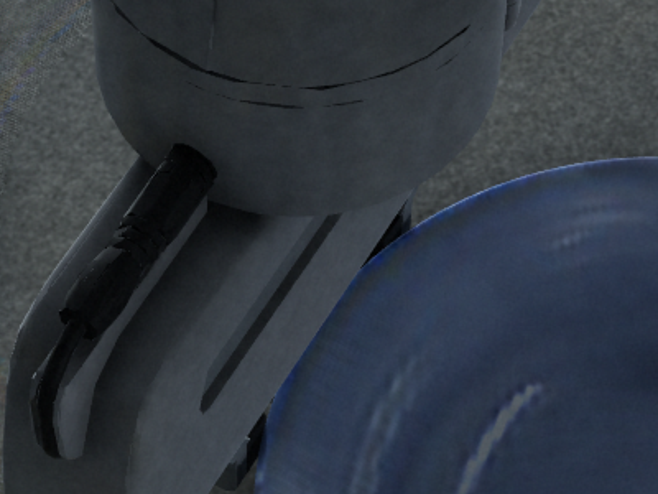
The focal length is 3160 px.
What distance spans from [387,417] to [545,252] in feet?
0.202

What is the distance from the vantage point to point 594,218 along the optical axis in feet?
2.628

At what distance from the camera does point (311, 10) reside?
60.9 cm

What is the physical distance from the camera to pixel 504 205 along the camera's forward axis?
797 mm

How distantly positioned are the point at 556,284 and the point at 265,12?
0.208 m

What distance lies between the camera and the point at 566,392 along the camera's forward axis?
2.590 ft

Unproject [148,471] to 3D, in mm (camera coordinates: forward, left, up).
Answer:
(658, 37, -47)

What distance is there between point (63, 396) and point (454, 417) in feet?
0.566

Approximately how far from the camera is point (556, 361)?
31.23 inches

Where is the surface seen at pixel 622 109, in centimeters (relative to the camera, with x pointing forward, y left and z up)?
(84.6, -7.8, 3.7)

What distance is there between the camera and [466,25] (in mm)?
631

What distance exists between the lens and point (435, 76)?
0.635 meters

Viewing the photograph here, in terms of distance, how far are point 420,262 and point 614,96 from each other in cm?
9.2

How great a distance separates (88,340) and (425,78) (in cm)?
8.6

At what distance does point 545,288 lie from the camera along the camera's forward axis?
797 mm

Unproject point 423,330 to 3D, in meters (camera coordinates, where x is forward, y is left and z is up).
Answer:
(0.786, -0.023, -0.021)

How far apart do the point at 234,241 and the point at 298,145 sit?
1.22 inches

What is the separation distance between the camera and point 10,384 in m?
0.657
